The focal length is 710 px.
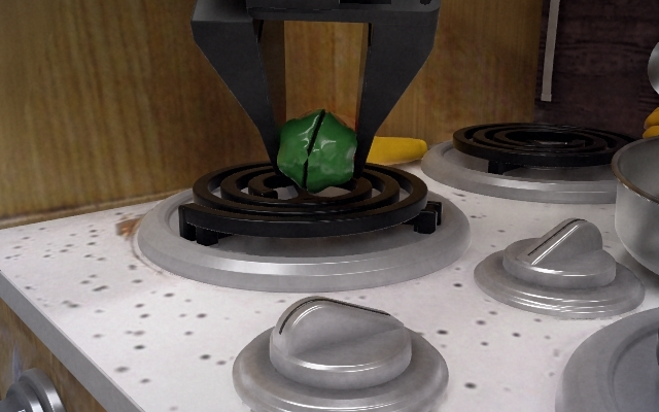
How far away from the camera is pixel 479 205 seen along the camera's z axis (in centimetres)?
34.3

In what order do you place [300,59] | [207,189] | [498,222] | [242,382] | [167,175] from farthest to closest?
1. [300,59]
2. [167,175]
3. [498,222]
4. [207,189]
5. [242,382]

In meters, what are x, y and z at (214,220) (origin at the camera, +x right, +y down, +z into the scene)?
(-0.041, 0.005, 0.257)

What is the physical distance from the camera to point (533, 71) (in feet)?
1.716

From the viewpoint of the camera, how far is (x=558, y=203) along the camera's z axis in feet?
1.133

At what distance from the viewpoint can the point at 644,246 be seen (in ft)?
0.786

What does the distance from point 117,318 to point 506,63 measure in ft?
1.196

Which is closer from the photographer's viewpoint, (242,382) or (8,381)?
(242,382)

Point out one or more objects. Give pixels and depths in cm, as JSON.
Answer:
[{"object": "hob knob", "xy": [302, 344], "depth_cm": 17.5}]

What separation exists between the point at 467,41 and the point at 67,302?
0.328 metres

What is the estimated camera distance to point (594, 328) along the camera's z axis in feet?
0.706

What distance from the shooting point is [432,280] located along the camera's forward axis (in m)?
0.251

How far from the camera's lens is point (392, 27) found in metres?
0.223

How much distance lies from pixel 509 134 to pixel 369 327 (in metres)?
0.264

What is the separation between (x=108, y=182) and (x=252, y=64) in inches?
4.97

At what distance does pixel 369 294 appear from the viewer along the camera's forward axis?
239mm

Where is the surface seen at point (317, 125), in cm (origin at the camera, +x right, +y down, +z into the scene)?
(-0.4, -3.0, 26.3)
